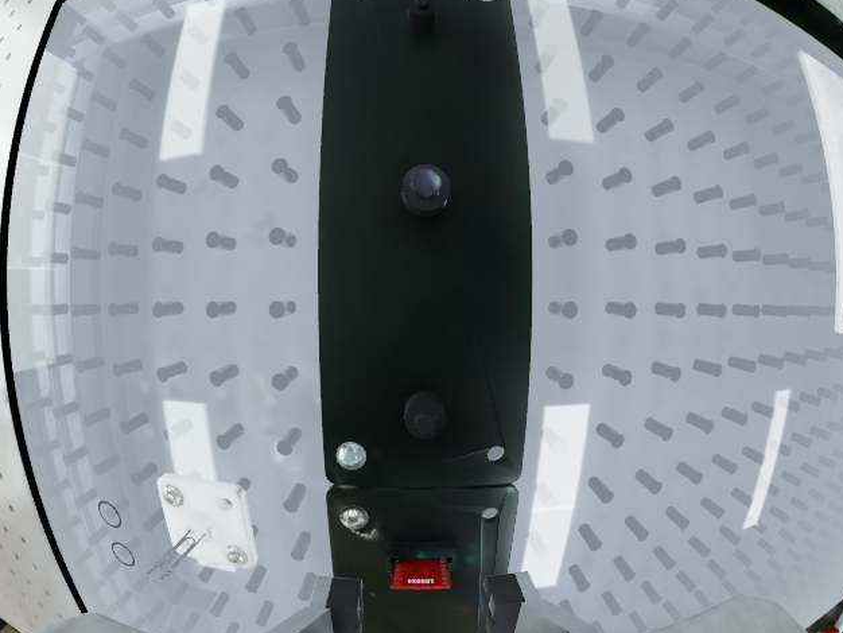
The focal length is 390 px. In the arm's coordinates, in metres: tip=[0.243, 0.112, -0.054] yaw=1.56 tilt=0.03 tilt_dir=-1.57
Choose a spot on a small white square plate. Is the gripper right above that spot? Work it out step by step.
Small white square plate: at (204, 508)
Where the gripper would land: (422, 564)
Gap right in the image ≈ -0.086 m
Gap up in the image ≈ 0.017 m
Image right, in the arm's axes = (cos(yaw), sin(yaw)) = (cos(1.56), sin(1.56)) = (0.011, 1.000)
Image up, in the arm's axes = (-sin(yaw), cos(yaw)) = (-1.000, 0.011)
Move = gap right * image right + gap up * image up = -0.086 * (0.011, 1.000) + 0.017 * (-1.000, 0.011) = (-0.018, -0.086) m
Target = tip + move = (0.243, 0.112) + (-0.018, -0.086) = (0.225, 0.026) m
Length of the move = sqrt((-0.018)^2 + (-0.086)^2) = 0.088 m
Lined up (within 0.02 m)? 0.088 >= 0.02, so no
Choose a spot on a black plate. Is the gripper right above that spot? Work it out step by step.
Black plate: at (436, 268)
Where the gripper would land: (422, 564)
Gap right in the image ≈ 0.004 m
Gap up in the image ≈ 0.108 m
Image right, in the arm's axes = (cos(yaw), sin(yaw)) = (cos(1.56), sin(1.56)) = (0.011, 1.000)
Image up, in the arm's axes = (-sin(yaw), cos(yaw)) = (-1.000, 0.011)
Move = gap right * image right + gap up * image up = 0.004 * (0.011, 1.000) + 0.108 * (-1.000, 0.011) = (-0.108, 0.005) m
Target = tip + move = (0.243, 0.112) + (-0.108, 0.005) = (0.135, 0.117) m
Length of the move = sqrt((-0.108)^2 + 0.005^2) = 0.108 m
Lined up (within 0.02 m)? 0.108 >= 0.02, so no
